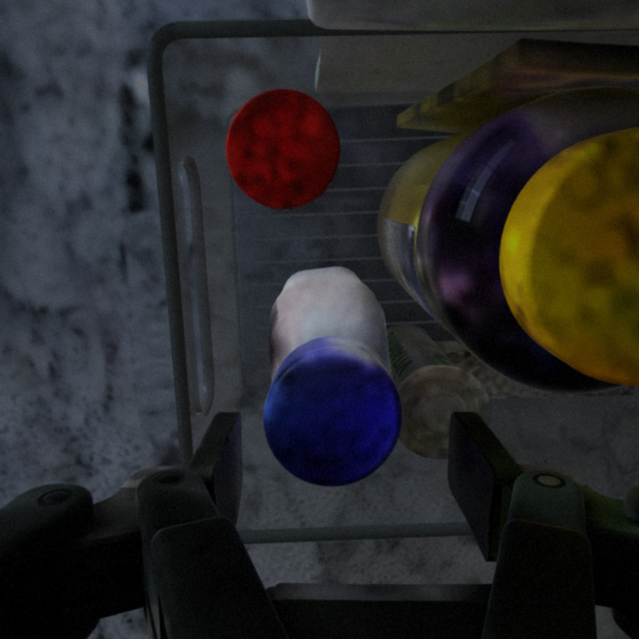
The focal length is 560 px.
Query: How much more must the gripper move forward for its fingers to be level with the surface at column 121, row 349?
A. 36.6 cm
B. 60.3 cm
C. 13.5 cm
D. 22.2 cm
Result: C
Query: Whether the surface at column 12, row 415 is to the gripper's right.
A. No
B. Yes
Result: A
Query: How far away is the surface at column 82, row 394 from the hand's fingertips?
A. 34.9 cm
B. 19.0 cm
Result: B
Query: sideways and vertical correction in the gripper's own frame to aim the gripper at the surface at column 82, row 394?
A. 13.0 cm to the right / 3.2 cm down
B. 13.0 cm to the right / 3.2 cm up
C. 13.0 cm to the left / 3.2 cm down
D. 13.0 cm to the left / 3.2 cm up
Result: C
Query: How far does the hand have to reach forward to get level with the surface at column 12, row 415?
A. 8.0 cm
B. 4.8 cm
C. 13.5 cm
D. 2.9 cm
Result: C
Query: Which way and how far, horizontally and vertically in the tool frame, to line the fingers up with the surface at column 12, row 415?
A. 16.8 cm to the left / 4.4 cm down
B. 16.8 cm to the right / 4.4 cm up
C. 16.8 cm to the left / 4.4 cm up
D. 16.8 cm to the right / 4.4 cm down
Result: A
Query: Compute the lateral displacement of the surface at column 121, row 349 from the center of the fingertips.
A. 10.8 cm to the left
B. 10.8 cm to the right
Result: A
